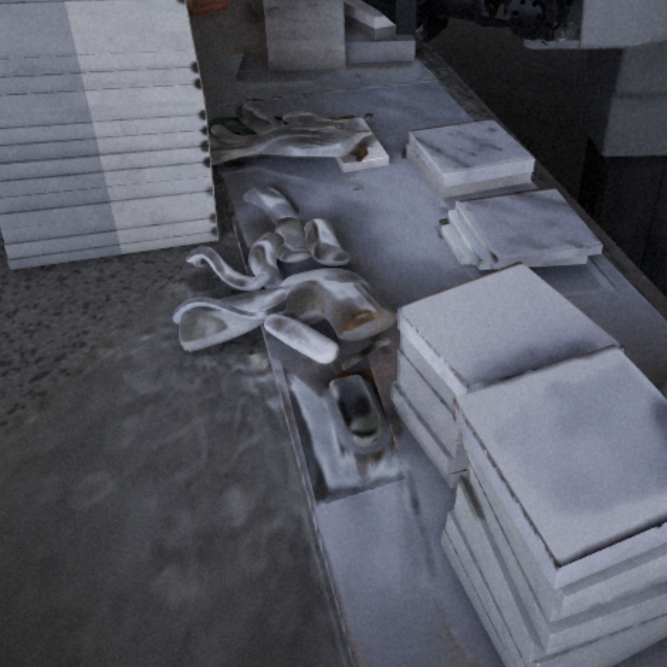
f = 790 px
(1) depth from camera for the surface at (625,141)
I need it in centimetres.
Solution: 133.7
(2) Is the surface at (565,182) less than 100 centimetres out from the lens?
Solution: No
(3) What's the camera depth reading for the surface at (525,274)? I need it in centimetres.
Solution: 51.9
(4) If I'm looking through this camera, how far away is the surface at (281,263)? I need it in centimetres.
Solution: 69.4
